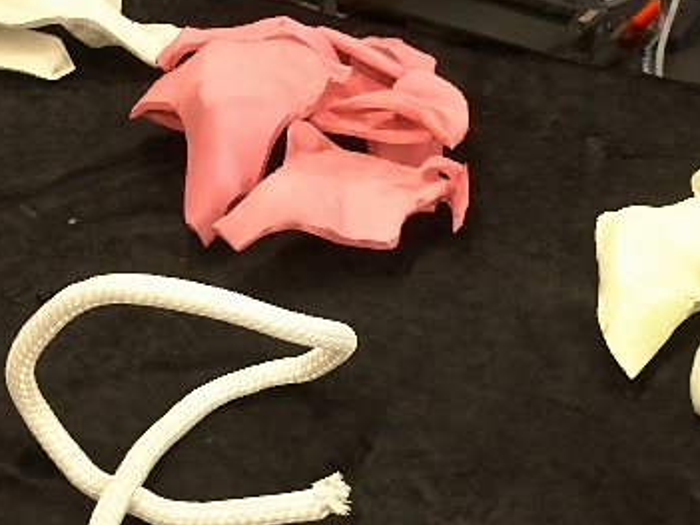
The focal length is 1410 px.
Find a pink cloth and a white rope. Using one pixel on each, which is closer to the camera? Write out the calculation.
Pink cloth: pixel (425, 114), depth ≈ 79.9 cm
White rope: pixel (314, 330), depth ≈ 61.4 cm
Compare the depths: 61.4 < 79.9
Answer: white rope
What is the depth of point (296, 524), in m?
0.622
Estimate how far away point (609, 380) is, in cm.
69.5
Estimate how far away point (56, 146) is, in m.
0.887
